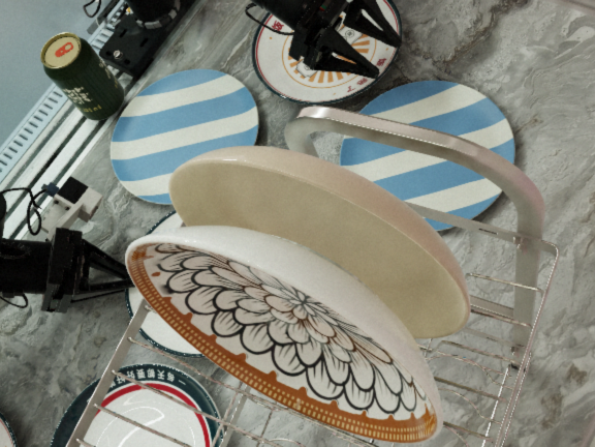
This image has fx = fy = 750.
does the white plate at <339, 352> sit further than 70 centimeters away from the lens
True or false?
False
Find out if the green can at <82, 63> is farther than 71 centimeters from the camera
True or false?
True
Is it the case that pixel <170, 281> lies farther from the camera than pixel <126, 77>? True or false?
False
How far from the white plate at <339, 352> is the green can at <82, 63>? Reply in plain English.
Just about 61.5 centimeters.
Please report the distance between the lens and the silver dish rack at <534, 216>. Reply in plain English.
43.7 centimeters, roughly.
